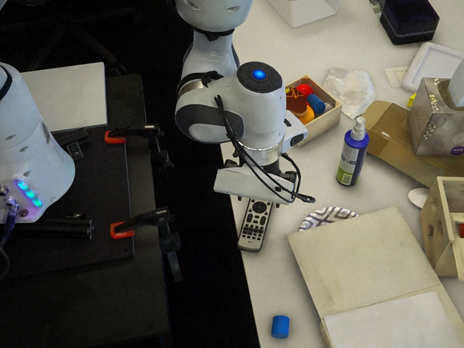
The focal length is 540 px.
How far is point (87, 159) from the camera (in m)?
1.02
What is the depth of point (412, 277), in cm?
101.1
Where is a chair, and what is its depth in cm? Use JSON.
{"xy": [60, 28], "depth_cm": 245.9}
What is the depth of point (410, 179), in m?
1.20
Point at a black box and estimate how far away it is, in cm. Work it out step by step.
Position in the image: (419, 22)
Opposite edges: (381, 23), (438, 15)
Apparent size = sqrt((438 - 381)**2 + (23 - 15)**2) = 58 px
Real size ~ 15.8 cm
Depth = focal length * real size / apparent size = 540 * 15.8 / 58 = 147.1 cm
